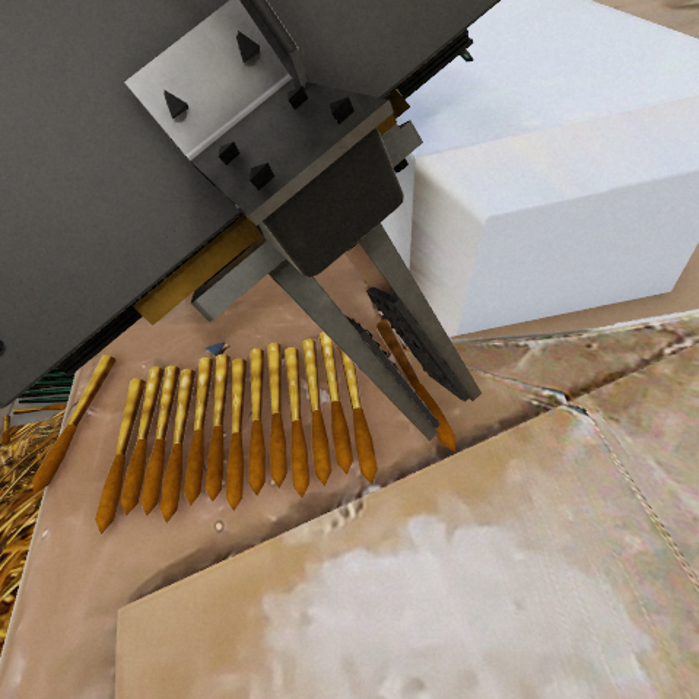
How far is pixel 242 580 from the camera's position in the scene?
0.425 ft

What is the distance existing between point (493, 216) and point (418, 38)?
0.208 ft

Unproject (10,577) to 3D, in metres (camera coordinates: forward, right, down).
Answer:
(0.297, -0.241, 0.160)

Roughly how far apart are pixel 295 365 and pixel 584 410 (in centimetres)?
11.2

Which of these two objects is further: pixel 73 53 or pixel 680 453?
pixel 680 453

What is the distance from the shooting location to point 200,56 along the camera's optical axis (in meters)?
0.07

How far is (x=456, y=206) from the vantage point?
13.1 centimetres

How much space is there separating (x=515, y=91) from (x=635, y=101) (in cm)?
3.6

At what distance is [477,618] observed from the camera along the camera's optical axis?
11.5 cm

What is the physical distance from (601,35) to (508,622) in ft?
0.67

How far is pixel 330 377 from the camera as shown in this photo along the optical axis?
17.1cm

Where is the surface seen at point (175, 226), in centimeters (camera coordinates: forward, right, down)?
(8.5, -3.7, -2.6)

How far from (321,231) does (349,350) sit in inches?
2.07

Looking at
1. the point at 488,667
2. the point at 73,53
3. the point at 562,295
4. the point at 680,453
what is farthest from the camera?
the point at 562,295

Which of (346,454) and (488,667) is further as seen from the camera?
(346,454)

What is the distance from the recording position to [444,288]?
15.8cm

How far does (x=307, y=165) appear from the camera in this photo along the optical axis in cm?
5.8

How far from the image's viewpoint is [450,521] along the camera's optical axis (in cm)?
13.1

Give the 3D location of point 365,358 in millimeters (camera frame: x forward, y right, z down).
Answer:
(118, 5, 2)

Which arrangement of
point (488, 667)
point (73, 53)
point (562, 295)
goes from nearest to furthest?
point (73, 53) < point (488, 667) < point (562, 295)

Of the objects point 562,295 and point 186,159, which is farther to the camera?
point 562,295

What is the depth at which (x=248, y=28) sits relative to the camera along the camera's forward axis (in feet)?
0.25

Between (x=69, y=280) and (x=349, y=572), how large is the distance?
10.8 centimetres
